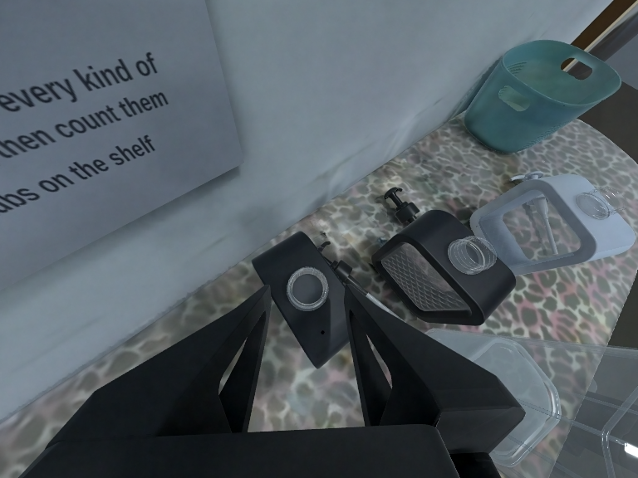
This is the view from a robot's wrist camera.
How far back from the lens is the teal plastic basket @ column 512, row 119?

12.4 inches

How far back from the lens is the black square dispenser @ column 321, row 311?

5.4 inches

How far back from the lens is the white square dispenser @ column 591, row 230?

7.1 inches

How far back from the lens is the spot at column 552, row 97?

15.3 inches

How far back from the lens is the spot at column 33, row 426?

7.1 inches

